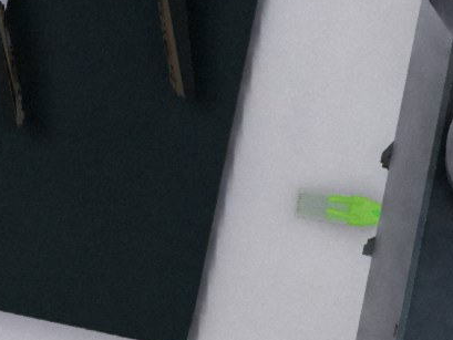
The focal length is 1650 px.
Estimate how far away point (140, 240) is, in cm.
66.1
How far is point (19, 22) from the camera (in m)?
0.67
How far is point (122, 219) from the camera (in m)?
0.66
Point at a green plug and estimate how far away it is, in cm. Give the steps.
Location: (332, 205)
Edge pixels: (296, 201), (371, 213)
Apparent span = √((371 − 296)² + (213 − 201)²) = 76 px
Real span ≈ 3.1 cm
Depth = focal length × real span / apparent span = 1650 × 3.1 / 76 = 67.3 cm
